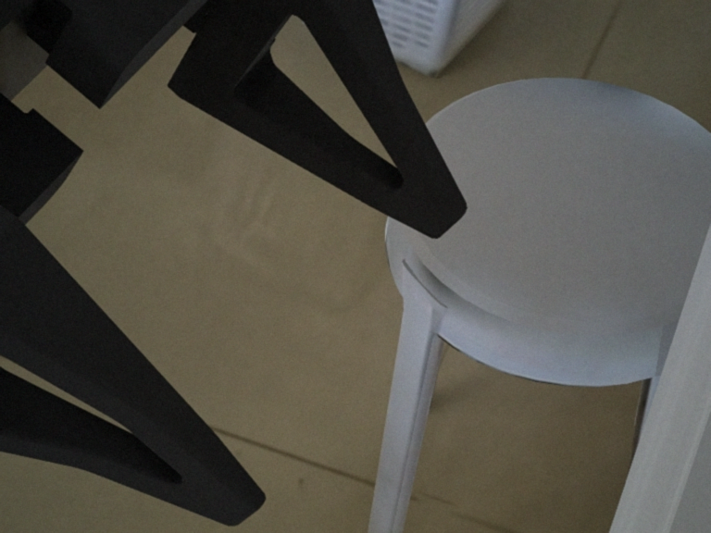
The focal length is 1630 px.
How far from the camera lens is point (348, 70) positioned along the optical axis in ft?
1.181

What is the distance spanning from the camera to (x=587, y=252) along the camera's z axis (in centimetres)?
127.7

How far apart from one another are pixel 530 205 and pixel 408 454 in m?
0.255

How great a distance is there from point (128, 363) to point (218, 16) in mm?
106

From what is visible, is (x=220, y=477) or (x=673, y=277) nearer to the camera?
(x=220, y=477)

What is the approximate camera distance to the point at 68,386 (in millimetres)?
296

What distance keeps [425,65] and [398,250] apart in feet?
2.596

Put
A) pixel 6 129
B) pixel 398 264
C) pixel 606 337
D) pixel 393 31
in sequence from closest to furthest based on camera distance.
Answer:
1. pixel 6 129
2. pixel 606 337
3. pixel 398 264
4. pixel 393 31

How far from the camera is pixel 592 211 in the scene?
4.286 feet

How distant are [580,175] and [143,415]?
1062 millimetres

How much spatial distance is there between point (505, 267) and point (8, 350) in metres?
0.991

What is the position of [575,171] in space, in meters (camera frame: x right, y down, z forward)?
(0.180, -0.078, 1.336)

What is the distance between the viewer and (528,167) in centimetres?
133.9

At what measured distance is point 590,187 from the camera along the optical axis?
4.346 ft

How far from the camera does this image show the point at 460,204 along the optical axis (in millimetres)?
370

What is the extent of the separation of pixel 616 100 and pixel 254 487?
112.4 cm

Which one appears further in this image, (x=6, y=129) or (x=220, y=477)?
(x=6, y=129)

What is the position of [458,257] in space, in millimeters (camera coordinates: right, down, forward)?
(80, -7, 1269)

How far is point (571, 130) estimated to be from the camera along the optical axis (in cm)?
136.9

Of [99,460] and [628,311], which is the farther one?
[628,311]

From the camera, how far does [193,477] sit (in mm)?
313

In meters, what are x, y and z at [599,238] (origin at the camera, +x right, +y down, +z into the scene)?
(0.192, -0.022, 1.287)

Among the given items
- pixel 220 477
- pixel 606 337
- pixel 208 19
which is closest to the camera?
pixel 220 477
